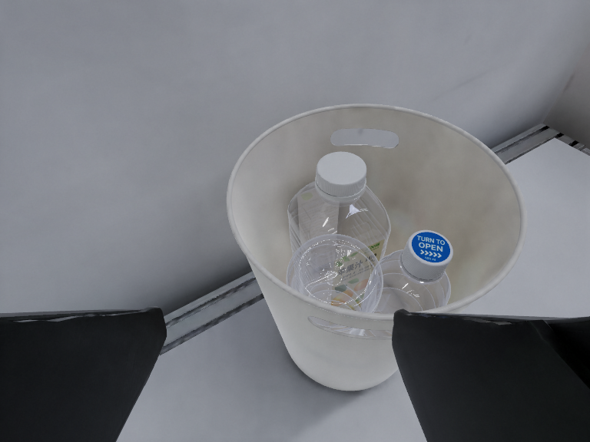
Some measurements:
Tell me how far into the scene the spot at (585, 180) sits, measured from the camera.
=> 0.539 meters
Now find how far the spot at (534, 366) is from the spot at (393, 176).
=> 0.288 meters
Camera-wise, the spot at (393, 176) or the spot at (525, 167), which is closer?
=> the spot at (393, 176)
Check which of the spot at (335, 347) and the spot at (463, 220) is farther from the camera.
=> the spot at (463, 220)
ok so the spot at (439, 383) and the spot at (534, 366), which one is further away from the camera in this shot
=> the spot at (439, 383)
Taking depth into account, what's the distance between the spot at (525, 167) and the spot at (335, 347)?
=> 0.543 meters
